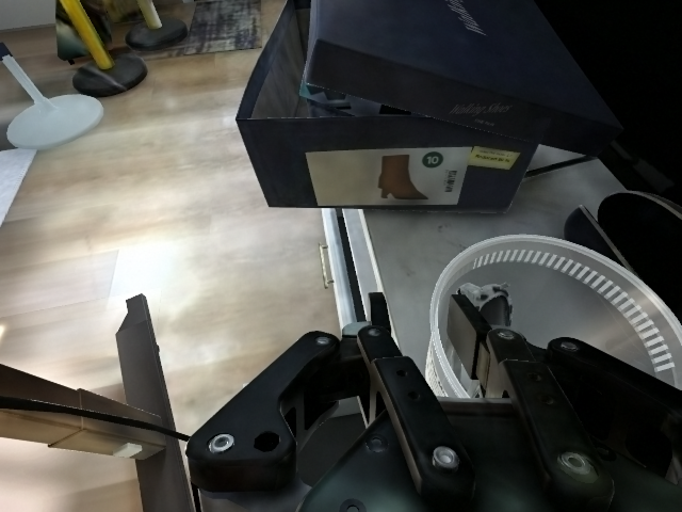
The nearer to the camera, of the spot at (236,229) and the dark blue box seen at (471,68), is the dark blue box seen at (471,68).
From the lens, the spot at (561,25) is about 40.1 cm away.
A straight line from the spot at (561,25) to the dark blue box seen at (471,68) would be 23.4 cm long.
Of the spot at (433,127) and the spot at (252,488), the one sitting further away is the spot at (433,127).
The camera depth at the spot at (276,157) is 33.9 cm.
